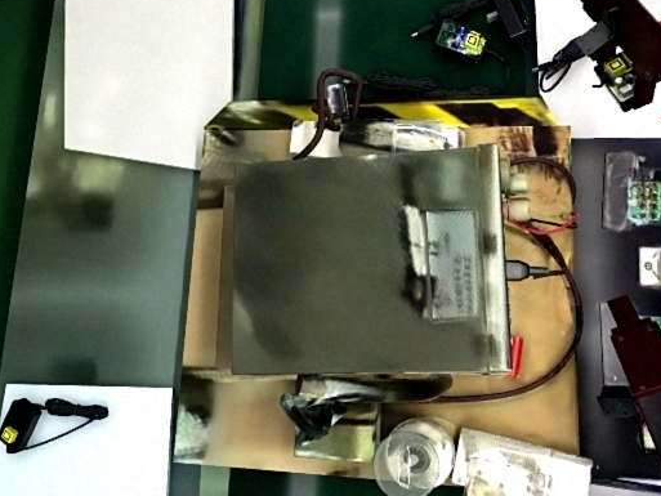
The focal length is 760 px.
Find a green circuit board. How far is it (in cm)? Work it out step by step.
Pixel: (642, 210)
Endpoints: (647, 181), (647, 224)
Span in pixels = 224 - 181 = 43 px
True span ~ 5.4 cm
Depth = focal length * true span / span in pixels = 760 * 5.4 / 43 = 95.4 cm
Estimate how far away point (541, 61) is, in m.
1.079
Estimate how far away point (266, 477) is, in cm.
104.4
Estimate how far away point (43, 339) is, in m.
1.155
